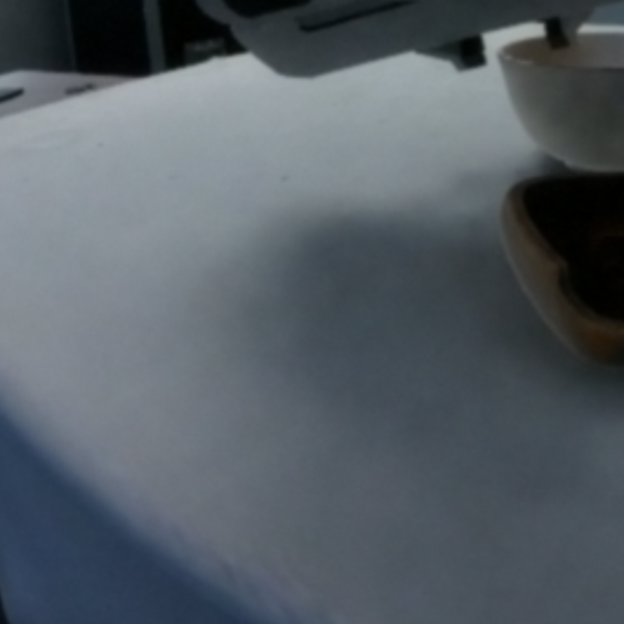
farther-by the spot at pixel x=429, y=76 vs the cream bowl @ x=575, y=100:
293 millimetres
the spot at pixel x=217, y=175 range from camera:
357 millimetres
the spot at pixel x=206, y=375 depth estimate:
193 millimetres
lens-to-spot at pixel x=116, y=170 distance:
389 millimetres
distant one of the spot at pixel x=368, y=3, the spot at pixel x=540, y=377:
the spot at pixel x=368, y=3
